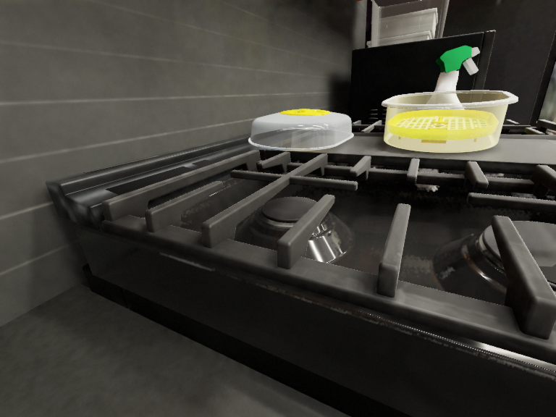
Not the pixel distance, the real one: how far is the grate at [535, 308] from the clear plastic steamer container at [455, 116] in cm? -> 32.5 centimeters
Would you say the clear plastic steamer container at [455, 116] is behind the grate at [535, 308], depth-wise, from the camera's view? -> yes
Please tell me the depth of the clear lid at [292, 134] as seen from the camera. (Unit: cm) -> 40.7 centimeters
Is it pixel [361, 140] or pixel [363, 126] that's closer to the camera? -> pixel [361, 140]
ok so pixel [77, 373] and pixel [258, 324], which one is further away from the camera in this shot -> pixel [77, 373]
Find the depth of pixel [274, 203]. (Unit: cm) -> 31.0 centimeters
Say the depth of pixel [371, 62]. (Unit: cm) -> 83.1 centimeters
